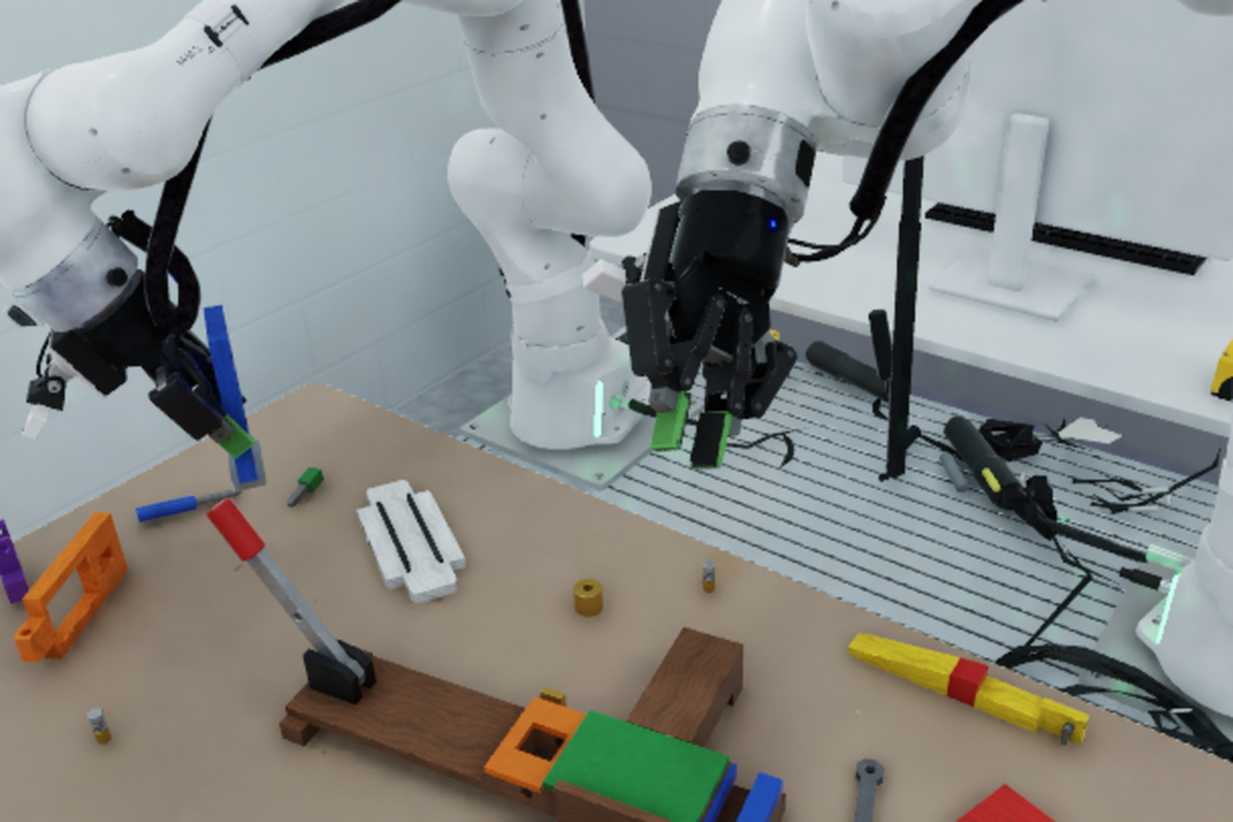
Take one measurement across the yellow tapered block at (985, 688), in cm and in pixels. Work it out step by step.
Real size ≈ 18.9 cm
Endpoints: (856, 634), (1084, 730)
Apparent size = √((1084 - 856)² + (730 - 634)²) = 247 px
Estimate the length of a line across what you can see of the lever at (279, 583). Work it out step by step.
Real size ≈ 15.7 cm
Endpoints: (216, 504), (340, 661)
Apparent size = √((340 - 216)² + (661 - 504)²) = 200 px
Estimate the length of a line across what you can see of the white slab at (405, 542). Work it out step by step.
Real size ≈ 7.7 cm
Endpoints: (374, 556), (447, 525)
Apparent size = √((447 - 374)² + (556 - 525)²) = 79 px
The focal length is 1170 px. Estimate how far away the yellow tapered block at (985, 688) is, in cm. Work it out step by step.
Depth = focal length · real size / apparent size = 1170 · 18.9 / 247 = 89.5 cm
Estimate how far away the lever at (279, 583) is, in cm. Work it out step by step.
Depth = focal length · real size / apparent size = 1170 · 15.7 / 200 = 91.8 cm
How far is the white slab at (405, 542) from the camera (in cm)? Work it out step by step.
Depth = focal length · real size / apparent size = 1170 · 7.7 / 79 = 114.0 cm
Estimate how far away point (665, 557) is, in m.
1.108
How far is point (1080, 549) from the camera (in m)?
1.301
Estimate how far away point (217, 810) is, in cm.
87.3
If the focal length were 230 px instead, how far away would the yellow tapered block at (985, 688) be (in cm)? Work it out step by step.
Depth = focal length · real size / apparent size = 230 · 18.9 / 247 = 17.6 cm
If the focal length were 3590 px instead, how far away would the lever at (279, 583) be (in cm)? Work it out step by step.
Depth = focal length · real size / apparent size = 3590 · 15.7 / 200 = 281.8 cm
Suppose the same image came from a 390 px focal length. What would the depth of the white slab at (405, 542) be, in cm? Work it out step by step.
Depth = focal length · real size / apparent size = 390 · 7.7 / 79 = 38.0 cm
